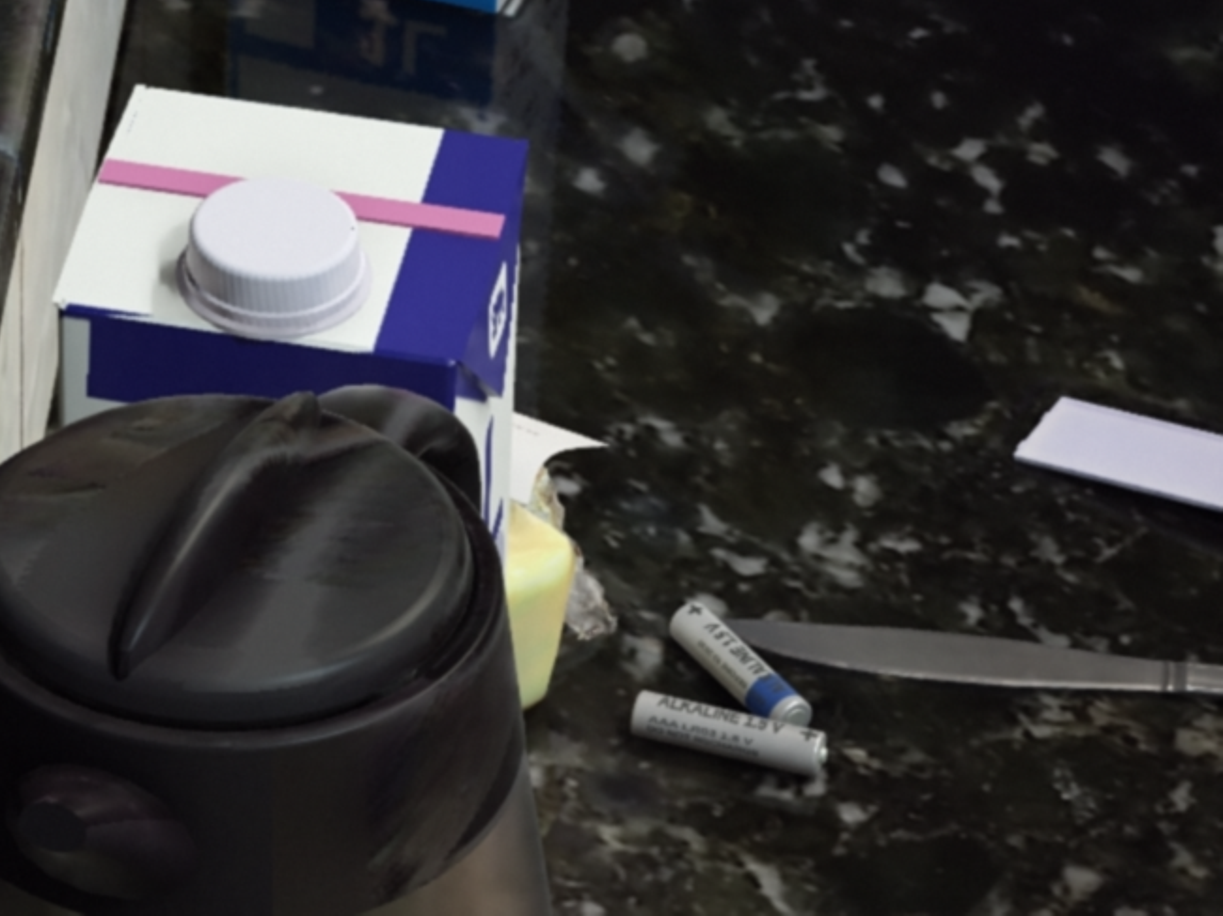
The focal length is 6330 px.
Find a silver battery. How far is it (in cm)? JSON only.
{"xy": [689, 721], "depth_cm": 142.4}
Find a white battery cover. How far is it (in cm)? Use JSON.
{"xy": [1139, 465], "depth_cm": 151.5}
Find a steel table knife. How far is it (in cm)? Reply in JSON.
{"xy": [1088, 672], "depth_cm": 145.3}
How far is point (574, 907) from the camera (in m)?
1.385
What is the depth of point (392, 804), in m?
1.054
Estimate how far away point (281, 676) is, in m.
1.042
